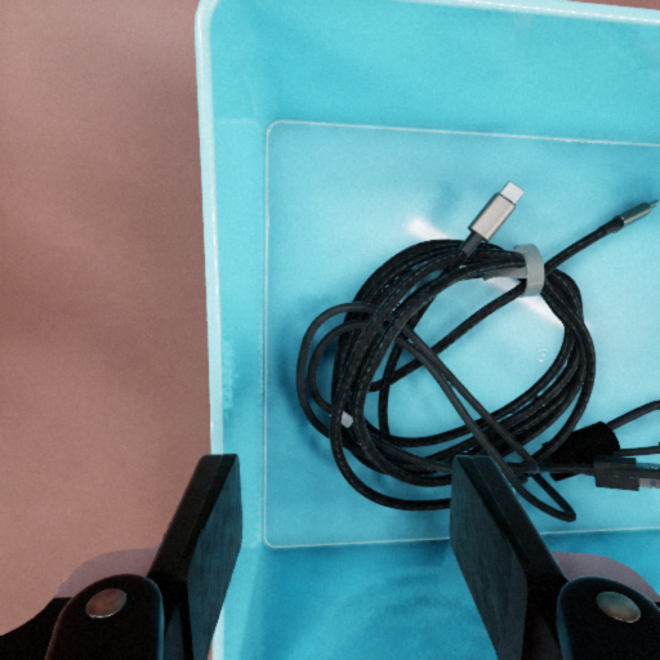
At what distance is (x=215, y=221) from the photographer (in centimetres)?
12.0

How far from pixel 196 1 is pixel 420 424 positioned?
0.731 feet

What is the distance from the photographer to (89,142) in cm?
20.3

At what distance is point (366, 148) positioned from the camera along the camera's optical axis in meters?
0.214

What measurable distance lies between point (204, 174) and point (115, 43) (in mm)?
128

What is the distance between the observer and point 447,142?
0.218 metres

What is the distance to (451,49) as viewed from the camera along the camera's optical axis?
139mm

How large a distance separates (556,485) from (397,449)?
0.111 metres

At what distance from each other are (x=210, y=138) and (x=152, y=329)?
0.427 ft

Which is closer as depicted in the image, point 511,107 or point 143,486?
point 511,107

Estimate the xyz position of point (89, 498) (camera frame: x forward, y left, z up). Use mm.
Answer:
(237, 124, -87)

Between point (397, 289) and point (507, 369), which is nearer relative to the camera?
point (397, 289)

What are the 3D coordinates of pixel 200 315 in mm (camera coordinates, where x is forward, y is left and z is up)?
(224, 63, 7)

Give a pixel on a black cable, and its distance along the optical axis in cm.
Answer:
(591, 453), 24.6 cm

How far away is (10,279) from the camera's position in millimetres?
211

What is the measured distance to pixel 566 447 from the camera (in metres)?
0.249

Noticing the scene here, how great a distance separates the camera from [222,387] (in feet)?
0.428

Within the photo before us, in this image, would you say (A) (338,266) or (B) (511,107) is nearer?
(B) (511,107)
